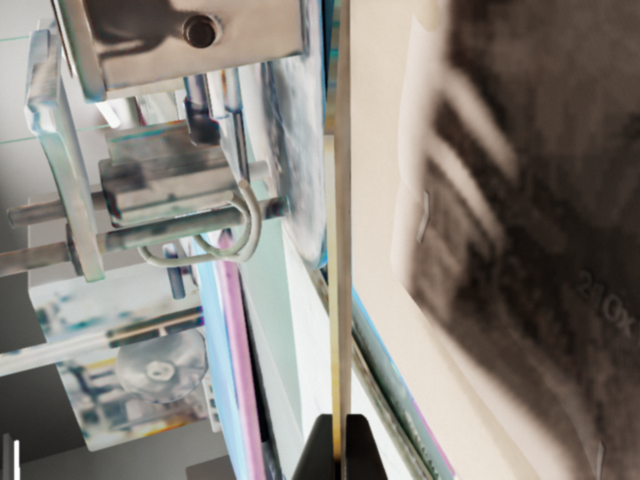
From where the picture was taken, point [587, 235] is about 18 cm away.
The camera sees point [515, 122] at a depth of 21 cm.
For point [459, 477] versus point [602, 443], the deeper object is point [459, 477].
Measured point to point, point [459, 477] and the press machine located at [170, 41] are 27 cm apart.
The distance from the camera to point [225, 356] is 137 cm.
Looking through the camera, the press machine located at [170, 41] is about 38 cm away.
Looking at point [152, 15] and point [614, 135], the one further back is point [152, 15].
